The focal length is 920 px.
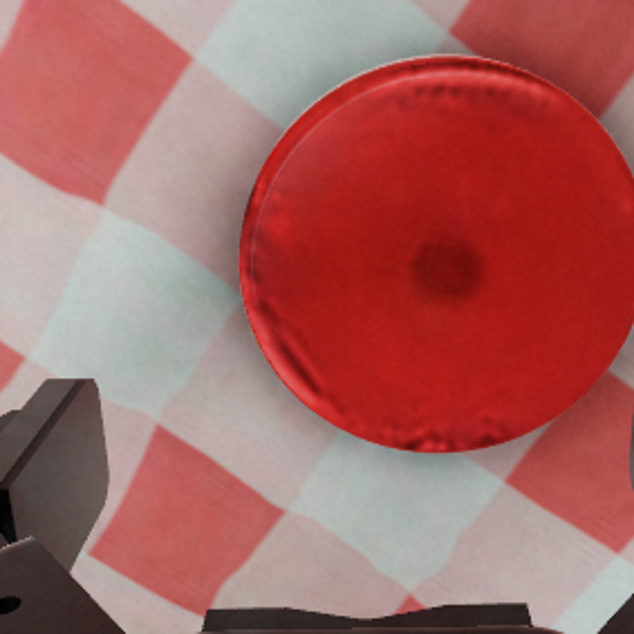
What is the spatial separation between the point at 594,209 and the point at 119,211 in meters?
0.11

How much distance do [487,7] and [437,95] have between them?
2.5cm

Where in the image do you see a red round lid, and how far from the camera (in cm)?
(511,296), 21.5 cm

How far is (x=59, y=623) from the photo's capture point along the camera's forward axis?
0.256 ft

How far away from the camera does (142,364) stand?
0.24 m

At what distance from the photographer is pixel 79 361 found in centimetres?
24.0

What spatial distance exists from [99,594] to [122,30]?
0.15 metres

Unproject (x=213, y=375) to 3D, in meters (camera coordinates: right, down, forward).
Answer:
(-0.026, 0.015, 0.240)

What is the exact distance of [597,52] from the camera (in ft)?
0.69

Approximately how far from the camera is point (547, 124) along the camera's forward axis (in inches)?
7.96

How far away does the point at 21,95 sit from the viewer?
219 mm

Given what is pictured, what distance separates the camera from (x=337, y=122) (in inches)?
8.04

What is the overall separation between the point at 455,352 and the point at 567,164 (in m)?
0.05

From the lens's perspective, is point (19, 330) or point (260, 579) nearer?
point (19, 330)

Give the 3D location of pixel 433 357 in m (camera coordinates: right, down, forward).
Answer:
(0.028, 0.010, 0.221)

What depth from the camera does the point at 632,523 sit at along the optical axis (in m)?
0.25
